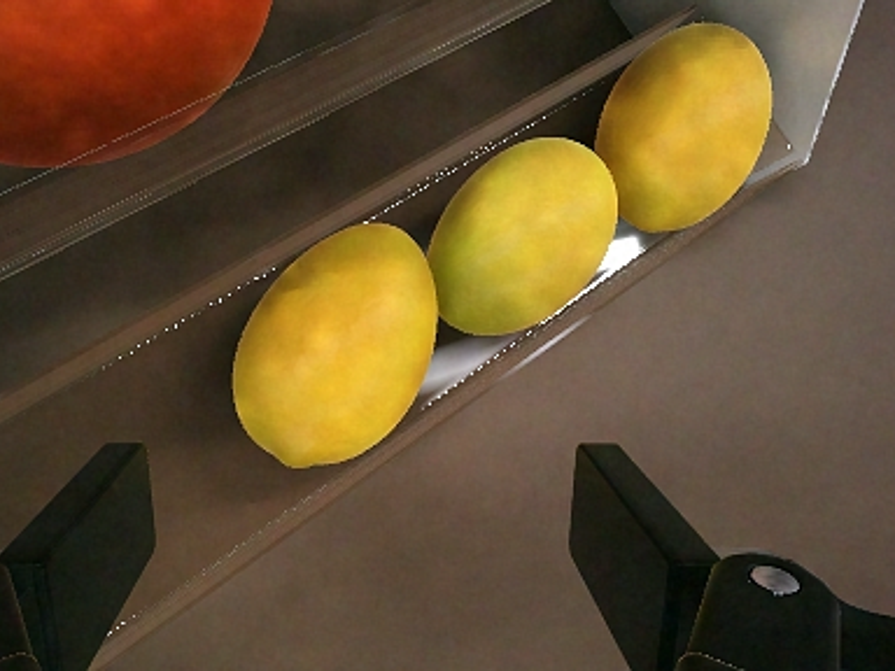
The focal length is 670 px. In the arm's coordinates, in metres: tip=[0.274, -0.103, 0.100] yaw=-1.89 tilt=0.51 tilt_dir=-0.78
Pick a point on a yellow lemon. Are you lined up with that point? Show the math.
Yellow lemon: at (341, 383)
Going straight down, the gripper lands at: (294, 469)
Gap right in the image: about 0.005 m
Gap up in the image: about 0.023 m
Image right, in the arm's axes = (cos(yaw), sin(yaw)) = (cos(-1.89), sin(-1.89)) = (-0.314, -0.949)
Image up, in the arm's axes = (-sin(yaw), cos(yaw)) = (0.949, -0.314)
Move = gap right * image right + gap up * image up = 0.005 * (-0.314, -0.949) + 0.023 * (0.949, -0.314) = (0.020, -0.012) m
Target = tip + move = (0.274, -0.103) + (0.020, -0.012) = (0.294, -0.115) m
Distance to move = sqrt(0.020^2 + (-0.012)^2) = 0.023 m
Lined up (within 0.02 m)? 0.023 >= 0.02, so no
